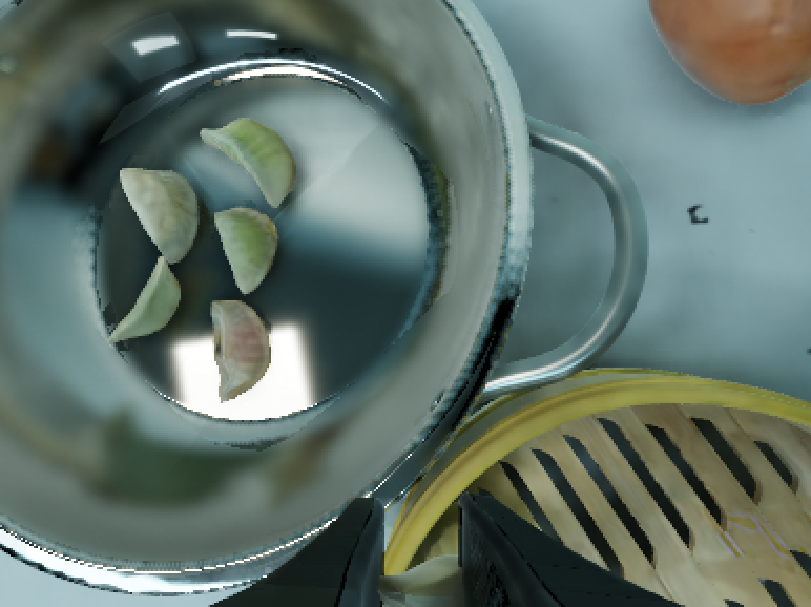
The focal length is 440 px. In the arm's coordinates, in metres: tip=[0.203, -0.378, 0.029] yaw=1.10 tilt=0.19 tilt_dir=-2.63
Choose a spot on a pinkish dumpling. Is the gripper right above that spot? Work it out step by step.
Pinkish dumpling: at (234, 332)
Where the gripper would land: (445, 427)
Offset right in the picture: about -0.102 m
Offset up in the picture: about 0.044 m
Picture right, in the arm's axes = (cos(yaw), sin(yaw)) = (cos(1.10), sin(1.10)) = (0.454, 0.891)
Picture up, in the arm's axes = (-sin(yaw), cos(yaw)) = (-0.891, 0.454)
Move = offset right * picture right + offset up * picture up = -0.102 * (0.454, 0.891) + 0.044 * (-0.891, 0.454) = (-0.086, -0.071) m
Target = tip + move = (0.203, -0.378) + (-0.086, -0.071) = (0.117, -0.449) m
Length of the move = sqrt((-0.086)^2 + (-0.071)^2) = 0.112 m
Lined up (within 0.02 m)? 0.112 >= 0.02, so no
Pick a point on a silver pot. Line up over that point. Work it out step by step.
Silver pot: at (76, 427)
Where the gripper would land: (445, 427)
Offset right in the picture: about -0.175 m
Offset up in the picture: about 0.001 m
Picture right, in the arm's axes = (cos(yaw), sin(yaw)) = (cos(1.10), sin(1.10)) = (0.454, 0.891)
Picture up, in the arm's axes = (-sin(yaw), cos(yaw)) = (-0.891, 0.454)
Move = offset right * picture right + offset up * picture up = -0.175 * (0.454, 0.891) + 0.001 * (-0.891, 0.454) = (-0.080, -0.155) m
Target = tip + move = (0.203, -0.378) + (-0.080, -0.155) = (0.123, -0.533) m
Length of the move = sqrt((-0.080)^2 + (-0.155)^2) = 0.174 m
Lined up before the move (within 0.02 m)? 0.174 >= 0.02, so no
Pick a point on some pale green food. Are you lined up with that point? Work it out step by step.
Pale green food: at (280, 169)
Where the gripper would land: (445, 427)
Offset right in the picture: about -0.083 m
Offset up in the picture: about 0.130 m
Picture right, in the arm's axes = (cos(yaw), sin(yaw)) = (cos(1.10), sin(1.10)) = (0.454, 0.891)
Picture up, in the arm's axes = (-sin(yaw), cos(yaw)) = (-0.891, 0.454)
Move = offset right * picture right + offset up * picture up = -0.083 * (0.454, 0.891) + 0.130 * (-0.891, 0.454) = (-0.154, -0.015) m
Target = tip + move = (0.203, -0.378) + (-0.154, -0.015) = (0.049, -0.393) m
Length of the move = sqrt((-0.154)^2 + (-0.015)^2) = 0.155 m
Lined up (within 0.02 m)? 0.155 >= 0.02, so no
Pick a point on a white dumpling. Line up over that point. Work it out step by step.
White dumpling: at (167, 204)
Where the gripper would land: (445, 427)
Offset right in the picture: about -0.142 m
Offset up in the picture: about 0.111 m
Picture right, in the arm's axes = (cos(yaw), sin(yaw)) = (cos(1.10), sin(1.10)) = (0.454, 0.891)
Picture up, in the arm's axes = (-sin(yaw), cos(yaw)) = (-0.891, 0.454)
Move = offset right * picture right + offset up * picture up = -0.142 * (0.454, 0.891) + 0.111 * (-0.891, 0.454) = (-0.163, -0.076) m
Target = tip + move = (0.203, -0.378) + (-0.163, -0.076) = (0.040, -0.454) m
Length of the move = sqrt((-0.163)^2 + (-0.076)^2) = 0.180 m
Lined up before the move (within 0.02 m)? 0.180 >= 0.02, so no
